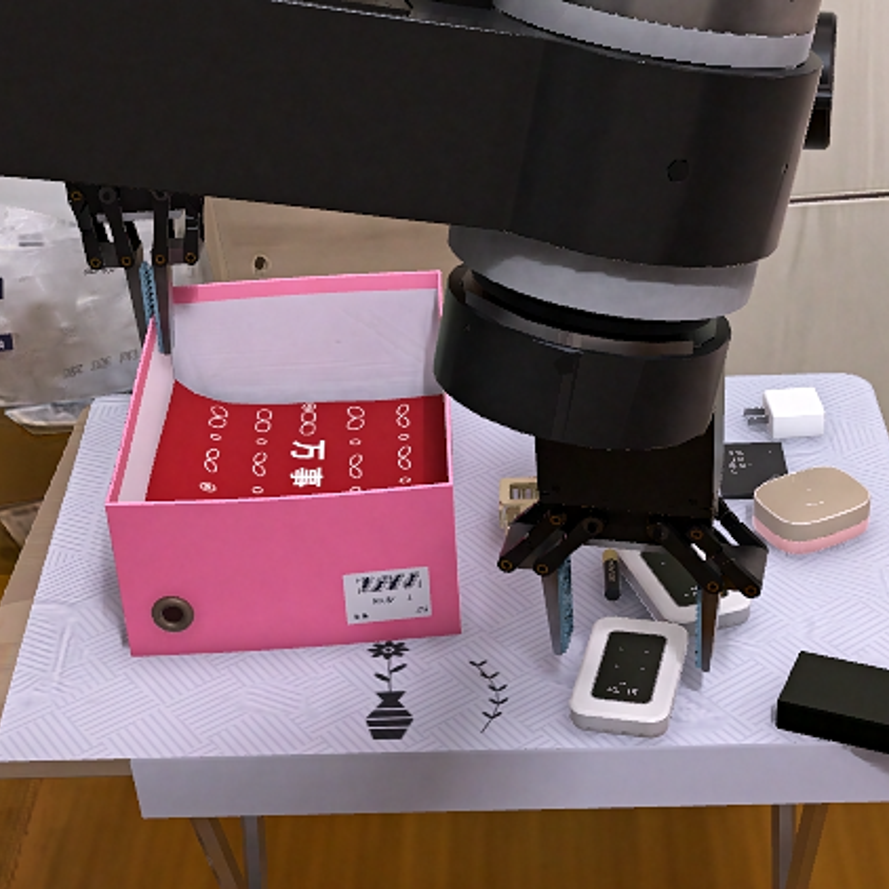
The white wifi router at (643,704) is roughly 58 mm across.
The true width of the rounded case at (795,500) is 76 mm.
